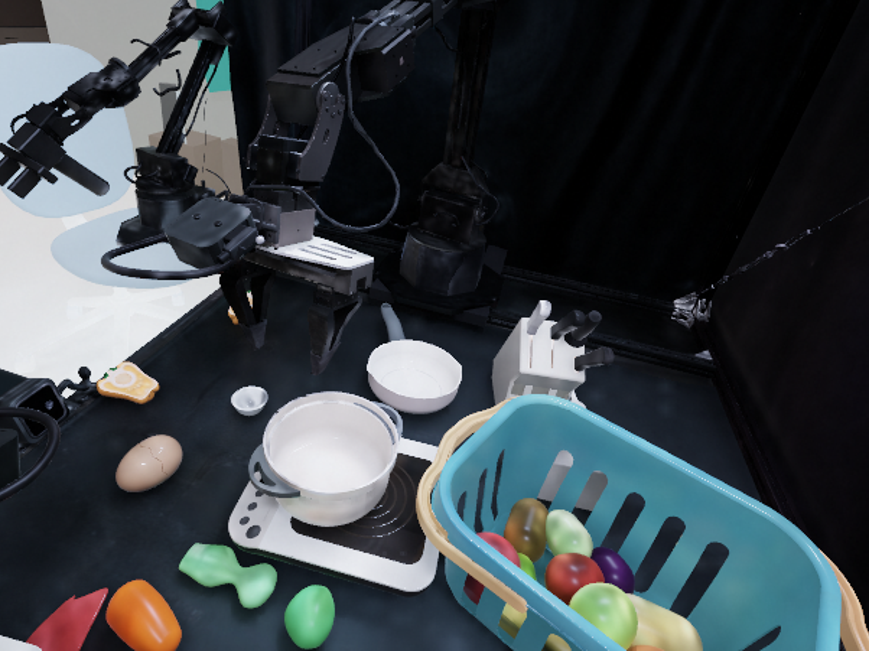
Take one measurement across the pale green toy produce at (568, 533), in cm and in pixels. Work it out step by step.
Actual size ≈ 3.5 cm
Edges: (545, 533), (588, 533)
Apparent size = 588 - 545 = 43 px
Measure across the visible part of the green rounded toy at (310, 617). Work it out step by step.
Actual size ≈ 3.6 cm
Edges: (284, 617), (334, 617)
Apparent size = 334 - 284 = 50 px
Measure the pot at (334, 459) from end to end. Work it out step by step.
Actual size ≈ 12.0 cm
Edges: (302, 521), (345, 392)
Apparent size = sqrt((345 - 302)^2 + (521 - 392)^2) = 136 px
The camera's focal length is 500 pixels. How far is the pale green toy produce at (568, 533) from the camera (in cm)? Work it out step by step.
Distance = focal length * actual size / apparent size = 500 * 3.5 / 43 = 40.7 cm
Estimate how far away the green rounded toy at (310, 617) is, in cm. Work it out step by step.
Distance = focal length * actual size / apparent size = 500 * 3.6 / 50 = 36.0 cm
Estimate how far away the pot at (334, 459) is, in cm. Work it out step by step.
Distance = focal length * actual size / apparent size = 500 * 12.0 / 136 = 44.1 cm
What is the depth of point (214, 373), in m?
0.62
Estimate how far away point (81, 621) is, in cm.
36.6
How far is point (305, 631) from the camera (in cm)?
35.4
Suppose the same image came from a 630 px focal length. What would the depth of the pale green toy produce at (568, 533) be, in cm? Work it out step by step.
Distance = focal length * actual size / apparent size = 630 * 3.5 / 43 = 51.3 cm
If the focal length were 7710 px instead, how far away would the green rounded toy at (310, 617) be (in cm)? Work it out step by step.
Distance = focal length * actual size / apparent size = 7710 * 3.6 / 50 = 555.1 cm
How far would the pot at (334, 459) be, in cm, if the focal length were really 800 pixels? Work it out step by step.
Distance = focal length * actual size / apparent size = 800 * 12.0 / 136 = 70.6 cm
